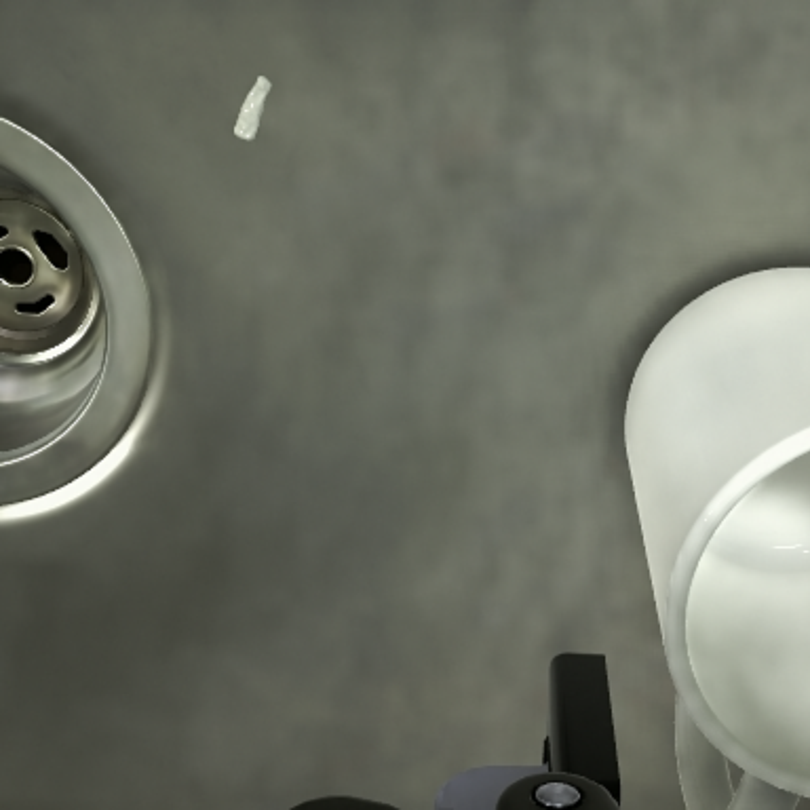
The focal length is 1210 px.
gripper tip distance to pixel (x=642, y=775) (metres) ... 0.207
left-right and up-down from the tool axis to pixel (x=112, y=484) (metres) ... 0.150 to the left, 0.012 down
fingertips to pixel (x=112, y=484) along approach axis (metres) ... 0.167
